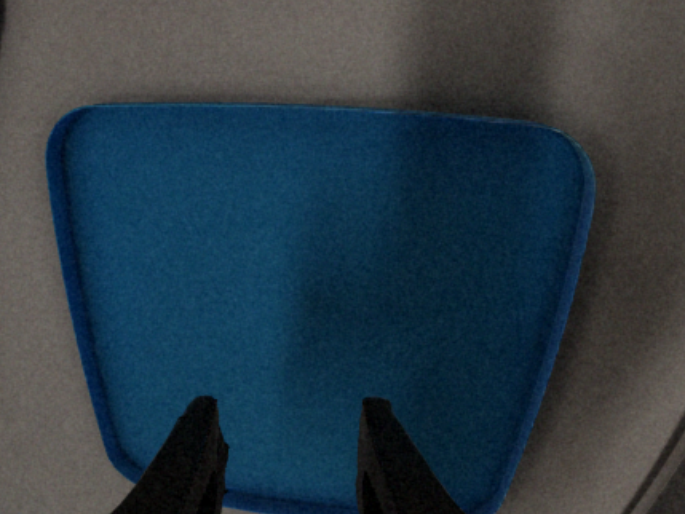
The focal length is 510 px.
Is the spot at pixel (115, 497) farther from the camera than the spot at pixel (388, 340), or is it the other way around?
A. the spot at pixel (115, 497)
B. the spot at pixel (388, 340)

A

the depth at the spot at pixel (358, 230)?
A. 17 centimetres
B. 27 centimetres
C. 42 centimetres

A

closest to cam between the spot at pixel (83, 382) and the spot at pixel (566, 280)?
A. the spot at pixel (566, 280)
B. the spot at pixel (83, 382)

A

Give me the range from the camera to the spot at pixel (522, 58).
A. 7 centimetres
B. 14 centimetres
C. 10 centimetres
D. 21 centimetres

B

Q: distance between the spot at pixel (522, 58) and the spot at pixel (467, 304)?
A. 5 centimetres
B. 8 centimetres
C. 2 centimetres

B

